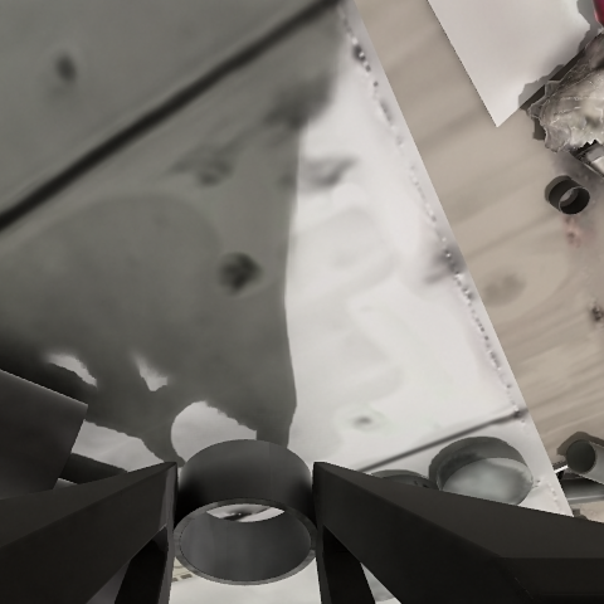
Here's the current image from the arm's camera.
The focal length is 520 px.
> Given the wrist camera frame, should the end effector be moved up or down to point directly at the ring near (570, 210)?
Up
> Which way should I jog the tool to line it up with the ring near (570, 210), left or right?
Right
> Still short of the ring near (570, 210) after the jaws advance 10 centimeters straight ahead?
Yes
